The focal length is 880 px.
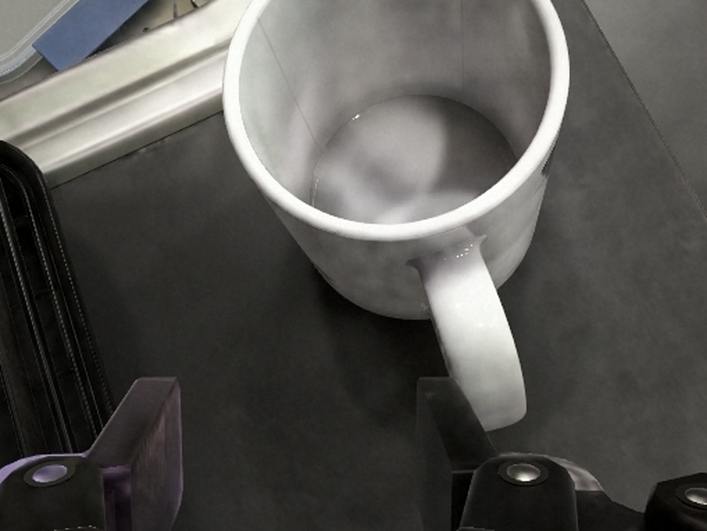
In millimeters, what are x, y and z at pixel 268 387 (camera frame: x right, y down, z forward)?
(-30, 43, 310)

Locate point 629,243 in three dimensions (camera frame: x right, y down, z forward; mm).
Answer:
(94, -7, 305)

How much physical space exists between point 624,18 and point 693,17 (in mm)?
92

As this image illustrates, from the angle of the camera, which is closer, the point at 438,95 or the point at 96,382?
the point at 96,382

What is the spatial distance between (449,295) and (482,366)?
1.9 centimetres

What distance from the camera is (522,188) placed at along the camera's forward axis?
0.212 metres

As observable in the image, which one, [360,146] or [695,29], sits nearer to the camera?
[360,146]

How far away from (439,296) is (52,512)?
0.137m

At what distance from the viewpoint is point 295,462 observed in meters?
0.302

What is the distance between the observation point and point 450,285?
0.713 ft

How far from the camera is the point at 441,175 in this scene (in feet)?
1.016

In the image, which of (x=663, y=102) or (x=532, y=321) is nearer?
(x=532, y=321)

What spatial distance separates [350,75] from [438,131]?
0.040m

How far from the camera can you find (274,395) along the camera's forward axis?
30.9cm

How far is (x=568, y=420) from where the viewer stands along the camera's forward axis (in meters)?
0.294

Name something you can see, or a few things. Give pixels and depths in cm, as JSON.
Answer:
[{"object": "black dish rack", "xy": [22, 416], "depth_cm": 18.8}]

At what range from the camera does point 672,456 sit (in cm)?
28.7

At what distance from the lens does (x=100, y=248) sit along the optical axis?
0.331m
